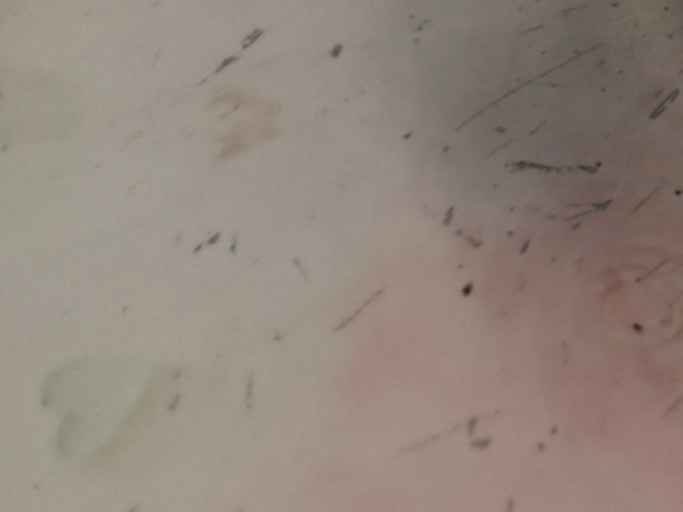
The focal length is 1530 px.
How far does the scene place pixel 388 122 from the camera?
464 millimetres

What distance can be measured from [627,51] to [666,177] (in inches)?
1.97

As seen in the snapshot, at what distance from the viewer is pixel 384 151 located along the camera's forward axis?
0.458 metres

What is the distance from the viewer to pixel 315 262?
17.41 inches

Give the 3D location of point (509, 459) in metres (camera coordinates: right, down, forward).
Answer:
(0.042, 0.051, 0.388)

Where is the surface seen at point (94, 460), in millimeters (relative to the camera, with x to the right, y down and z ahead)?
(-67, 55, 427)

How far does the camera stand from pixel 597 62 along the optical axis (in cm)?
45.3

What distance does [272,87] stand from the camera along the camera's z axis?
1.599ft

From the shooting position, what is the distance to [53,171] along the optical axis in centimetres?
49.5

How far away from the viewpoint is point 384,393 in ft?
1.346

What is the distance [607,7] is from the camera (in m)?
0.464

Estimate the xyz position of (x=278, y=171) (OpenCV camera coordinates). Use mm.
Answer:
(-19, -26, 466)

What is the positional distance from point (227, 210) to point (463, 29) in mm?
93

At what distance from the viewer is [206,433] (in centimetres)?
42.1
